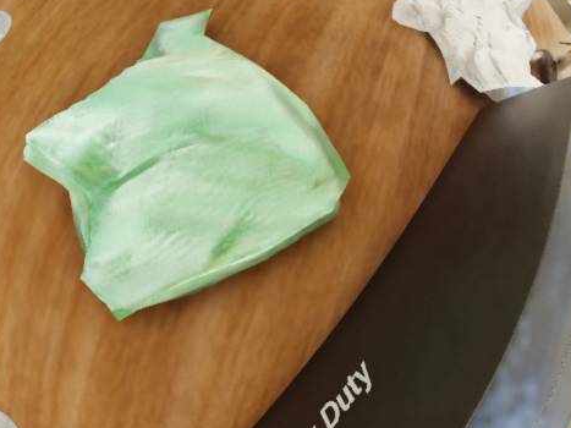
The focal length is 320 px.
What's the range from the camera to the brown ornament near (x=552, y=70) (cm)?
Roughly 15.3 cm.
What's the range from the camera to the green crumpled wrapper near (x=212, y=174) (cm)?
Roughly 7.7 cm.
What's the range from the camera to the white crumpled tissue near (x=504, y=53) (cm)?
Roughly 13.7 cm.
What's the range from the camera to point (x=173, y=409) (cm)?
Roughly 8.5 cm.
